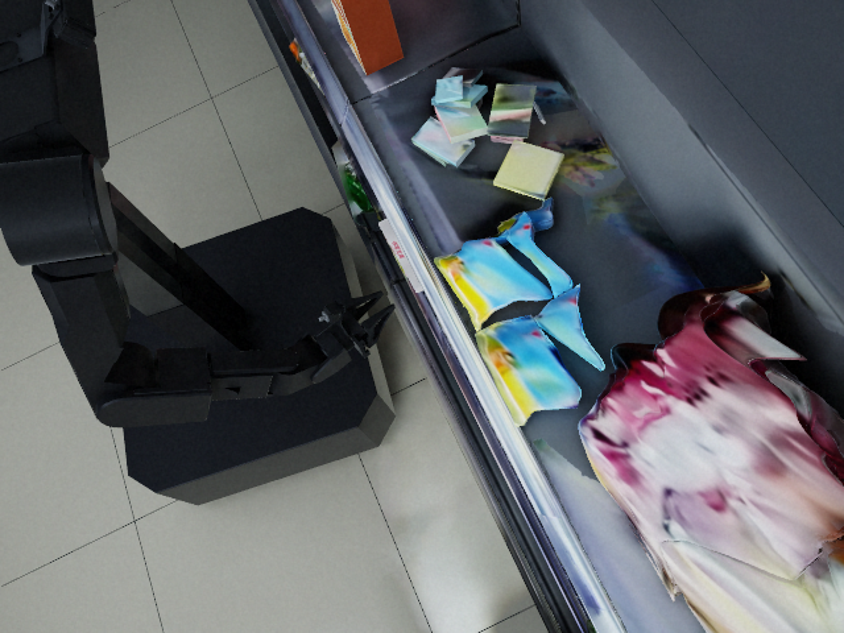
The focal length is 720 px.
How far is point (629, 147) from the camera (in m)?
0.994
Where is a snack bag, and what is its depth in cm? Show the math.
Pixel: (732, 435)
Edges: (665, 302), (740, 560)
Apparent size = sqrt((740 - 665)^2 + (560 - 302)^2) = 269 px
True size: about 29.2 cm
Depth = focal length * true size / apparent size = 720 * 29.2 / 269 = 78.2 cm
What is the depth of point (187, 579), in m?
1.774
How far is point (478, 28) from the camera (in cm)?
120.6
